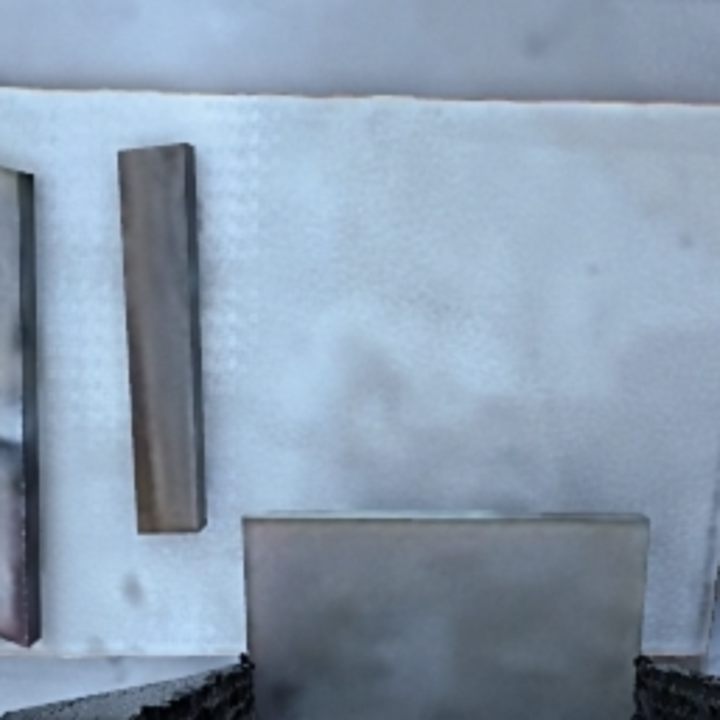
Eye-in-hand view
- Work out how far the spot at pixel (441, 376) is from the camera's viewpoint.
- 22.3 cm
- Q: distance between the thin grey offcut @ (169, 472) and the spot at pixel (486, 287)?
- 10.3 cm
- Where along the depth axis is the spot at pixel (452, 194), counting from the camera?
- 21.9 cm
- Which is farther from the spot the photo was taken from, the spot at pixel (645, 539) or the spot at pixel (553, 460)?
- the spot at pixel (553, 460)
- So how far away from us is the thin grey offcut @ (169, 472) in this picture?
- 22.0 cm
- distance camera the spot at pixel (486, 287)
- 22.1 cm
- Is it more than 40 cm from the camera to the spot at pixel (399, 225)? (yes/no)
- no
